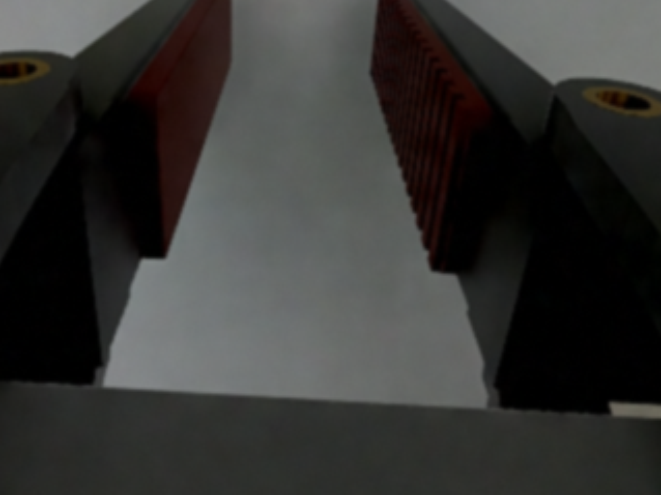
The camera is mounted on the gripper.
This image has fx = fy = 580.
the surface at [448, 305] depth value = 0.233 metres.
the surface at [276, 313] z distance from camera = 0.232 metres.
nearer of the surface at [351, 423] and the surface at [183, 272] = The surface at [351, 423].
the surface at [386, 150] depth (from camera) = 0.191 metres.
the surface at [222, 121] depth from viewpoint = 0.181 metres.
estimated 3D distance, the surface at [448, 305] to the surface at [351, 423] = 0.210 metres.
lens-to-surface at [160, 77] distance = 0.059 metres.
